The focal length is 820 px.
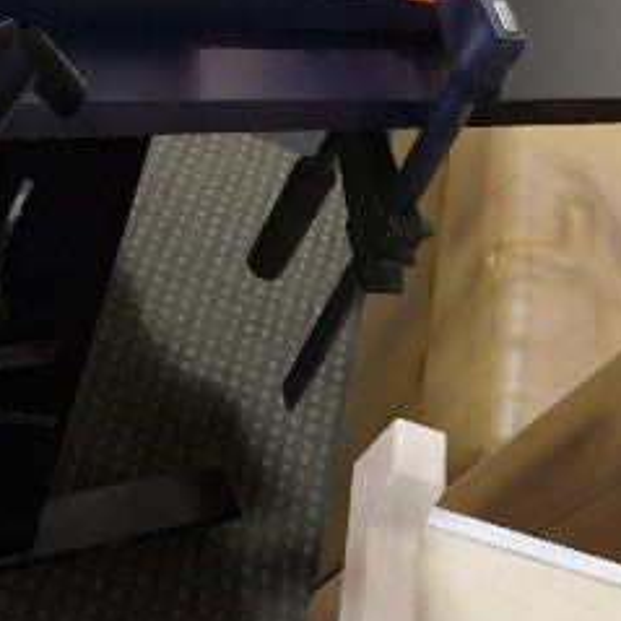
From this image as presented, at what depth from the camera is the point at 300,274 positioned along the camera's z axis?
4.474ft

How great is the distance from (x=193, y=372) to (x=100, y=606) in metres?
0.373

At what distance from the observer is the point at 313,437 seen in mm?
1177

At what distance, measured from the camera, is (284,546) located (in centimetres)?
105.2

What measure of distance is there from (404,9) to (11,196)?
7.97 inches

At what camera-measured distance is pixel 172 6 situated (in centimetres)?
33.2

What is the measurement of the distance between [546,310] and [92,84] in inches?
22.61

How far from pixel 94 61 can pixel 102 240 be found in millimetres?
176

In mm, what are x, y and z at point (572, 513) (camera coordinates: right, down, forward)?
(164, 131, 542)

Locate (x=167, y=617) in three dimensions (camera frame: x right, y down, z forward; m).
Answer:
(-0.169, 0.365, 0.932)

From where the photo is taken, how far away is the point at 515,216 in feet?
2.872

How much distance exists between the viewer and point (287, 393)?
513 mm

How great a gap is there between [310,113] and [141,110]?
7.3cm

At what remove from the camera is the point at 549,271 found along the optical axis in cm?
82.7

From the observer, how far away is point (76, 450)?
1018 mm

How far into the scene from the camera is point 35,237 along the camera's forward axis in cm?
44.7

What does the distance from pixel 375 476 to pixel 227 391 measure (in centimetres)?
88.8

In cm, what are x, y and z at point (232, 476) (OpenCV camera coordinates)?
(-10.5, 22.3, 108.6)
